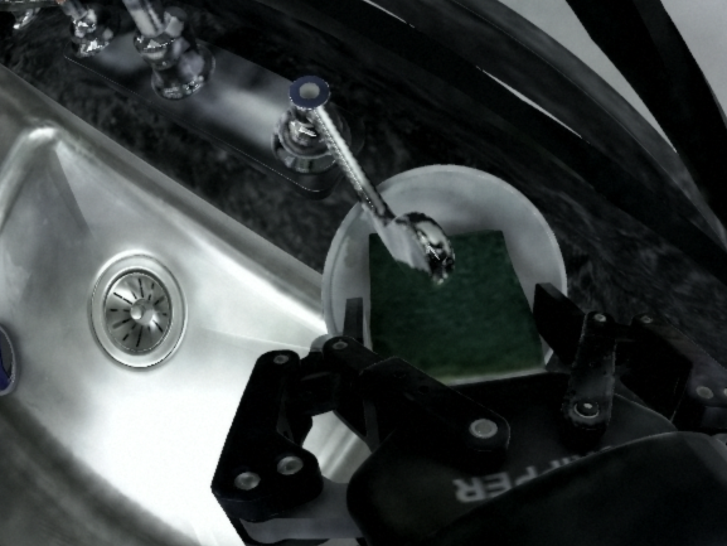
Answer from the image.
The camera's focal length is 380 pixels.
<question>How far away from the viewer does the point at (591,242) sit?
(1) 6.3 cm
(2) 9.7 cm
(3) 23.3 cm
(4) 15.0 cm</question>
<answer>(3)</answer>
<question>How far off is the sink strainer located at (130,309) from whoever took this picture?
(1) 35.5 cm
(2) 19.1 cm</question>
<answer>(1)</answer>
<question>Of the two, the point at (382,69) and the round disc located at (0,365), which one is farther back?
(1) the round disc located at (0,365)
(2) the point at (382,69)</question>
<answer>(1)</answer>
